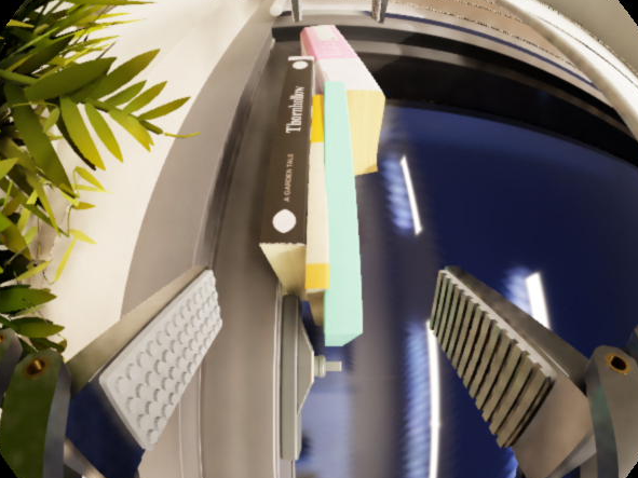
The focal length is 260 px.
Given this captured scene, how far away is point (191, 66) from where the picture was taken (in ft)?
0.728

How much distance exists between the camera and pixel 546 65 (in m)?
0.347

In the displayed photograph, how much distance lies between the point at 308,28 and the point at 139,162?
11.48 inches

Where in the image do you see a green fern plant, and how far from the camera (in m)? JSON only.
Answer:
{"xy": [67, 91], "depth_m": 0.041}

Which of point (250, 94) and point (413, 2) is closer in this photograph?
point (250, 94)

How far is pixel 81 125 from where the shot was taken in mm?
49

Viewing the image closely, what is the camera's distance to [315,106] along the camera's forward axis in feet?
0.589

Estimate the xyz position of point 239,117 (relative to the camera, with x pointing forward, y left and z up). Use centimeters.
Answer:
(24.0, 8.1, 12.4)

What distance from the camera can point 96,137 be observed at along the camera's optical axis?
0.124 meters

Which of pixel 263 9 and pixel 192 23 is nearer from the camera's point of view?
pixel 192 23

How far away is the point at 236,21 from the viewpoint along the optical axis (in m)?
0.321

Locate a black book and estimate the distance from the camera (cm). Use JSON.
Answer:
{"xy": [293, 107], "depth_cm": 17.4}

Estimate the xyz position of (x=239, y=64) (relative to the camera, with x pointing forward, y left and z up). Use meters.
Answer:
(0.276, 0.102, 0.223)

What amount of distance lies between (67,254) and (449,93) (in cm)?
54.5

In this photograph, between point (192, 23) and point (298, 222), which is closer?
point (298, 222)

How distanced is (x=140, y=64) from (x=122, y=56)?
0.293 meters

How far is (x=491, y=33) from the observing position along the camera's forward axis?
339 mm

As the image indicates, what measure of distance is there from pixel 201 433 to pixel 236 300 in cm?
9.9

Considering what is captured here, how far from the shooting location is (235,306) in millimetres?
175
